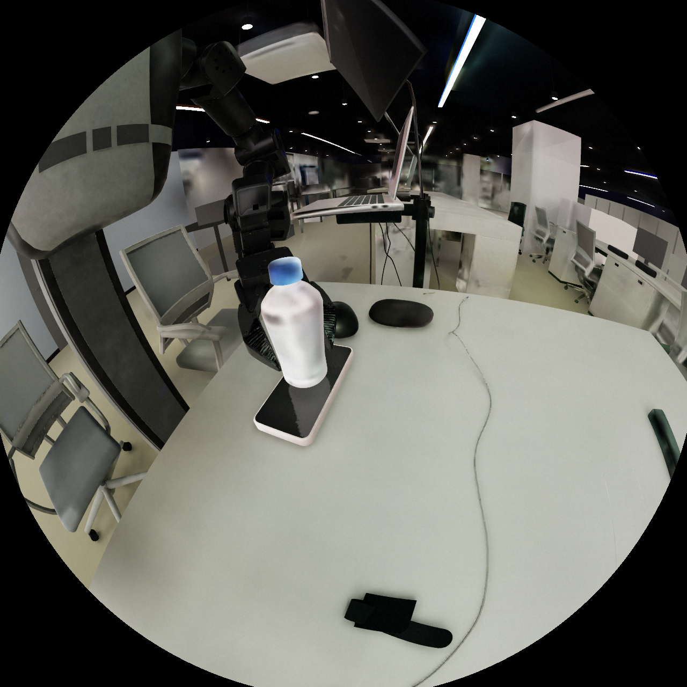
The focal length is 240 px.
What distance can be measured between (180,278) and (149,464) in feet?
3.21

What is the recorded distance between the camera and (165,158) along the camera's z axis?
183mm

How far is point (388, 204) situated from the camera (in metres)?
0.48

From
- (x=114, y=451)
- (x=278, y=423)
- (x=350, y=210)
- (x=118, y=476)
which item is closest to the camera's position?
(x=278, y=423)

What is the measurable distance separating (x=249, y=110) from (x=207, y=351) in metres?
0.90

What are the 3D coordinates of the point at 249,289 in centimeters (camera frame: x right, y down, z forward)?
(-12.6, -7.2, 30.6)

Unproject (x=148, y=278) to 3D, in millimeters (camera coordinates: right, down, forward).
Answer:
(-833, -276, 786)

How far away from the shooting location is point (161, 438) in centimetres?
43.8

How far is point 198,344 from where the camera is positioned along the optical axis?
3.246ft

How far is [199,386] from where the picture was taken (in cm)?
134.0

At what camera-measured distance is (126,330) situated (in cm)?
34.8

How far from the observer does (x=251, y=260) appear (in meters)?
0.30

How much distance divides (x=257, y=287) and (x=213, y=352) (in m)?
0.78

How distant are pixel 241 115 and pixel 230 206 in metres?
0.25

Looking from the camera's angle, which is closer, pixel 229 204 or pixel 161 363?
pixel 229 204

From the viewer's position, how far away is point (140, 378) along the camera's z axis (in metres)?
0.39

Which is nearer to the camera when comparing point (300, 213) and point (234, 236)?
point (234, 236)
